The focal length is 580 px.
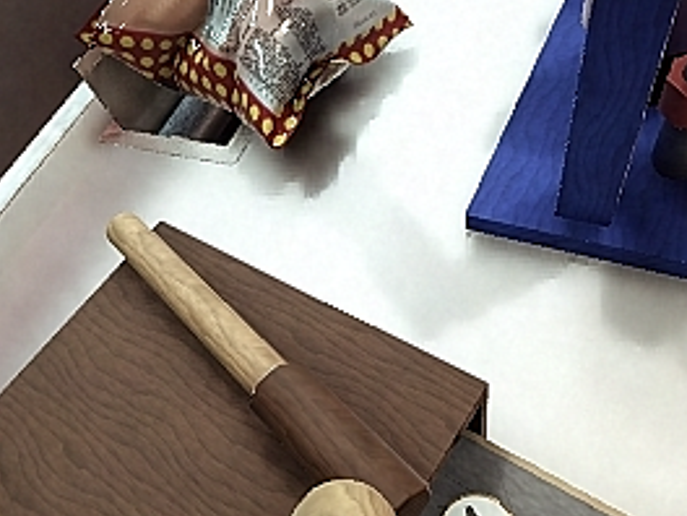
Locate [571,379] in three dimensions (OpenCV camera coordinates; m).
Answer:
(0.102, 0.059, 0.259)

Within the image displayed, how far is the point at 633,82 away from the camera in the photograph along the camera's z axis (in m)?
0.23

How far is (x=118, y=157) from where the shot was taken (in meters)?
0.42

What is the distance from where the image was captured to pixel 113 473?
0.619 ft

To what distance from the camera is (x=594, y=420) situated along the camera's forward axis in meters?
0.25

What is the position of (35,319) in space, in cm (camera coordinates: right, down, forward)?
(-19.0, 4.2, 34.5)

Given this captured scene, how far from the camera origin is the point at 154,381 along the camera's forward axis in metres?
0.21

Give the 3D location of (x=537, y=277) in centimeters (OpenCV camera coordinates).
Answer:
(9.7, 1.4, 29.6)

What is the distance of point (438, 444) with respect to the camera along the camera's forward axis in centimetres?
17.4

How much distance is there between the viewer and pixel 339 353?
201 mm

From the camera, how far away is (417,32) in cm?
43.8

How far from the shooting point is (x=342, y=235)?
1.107 feet
